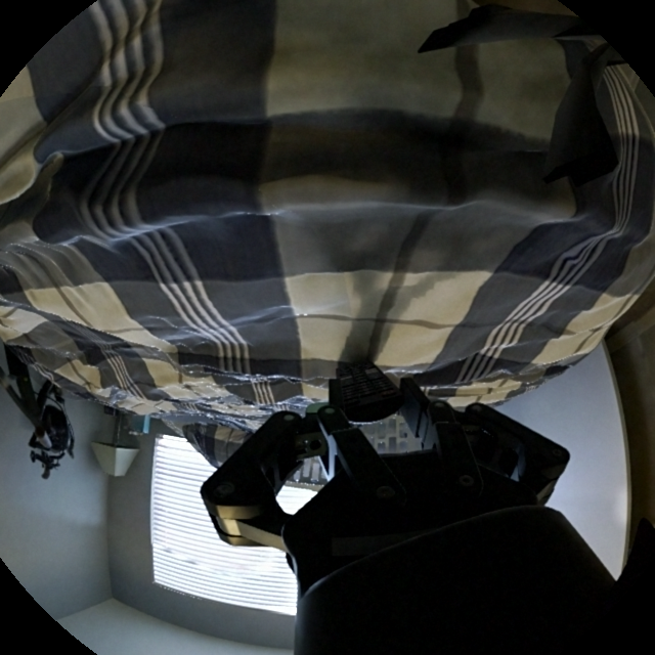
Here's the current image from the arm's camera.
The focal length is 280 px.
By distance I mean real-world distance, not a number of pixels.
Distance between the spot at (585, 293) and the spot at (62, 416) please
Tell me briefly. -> About 1754 millimetres, straight-line.
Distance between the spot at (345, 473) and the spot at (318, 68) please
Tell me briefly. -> About 148 millimetres, straight-line.
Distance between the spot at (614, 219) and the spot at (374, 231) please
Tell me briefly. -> About 175 millimetres, straight-line.
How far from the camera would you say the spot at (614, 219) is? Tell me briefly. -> It's 102 millimetres away.
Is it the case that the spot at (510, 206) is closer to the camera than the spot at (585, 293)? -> Yes.
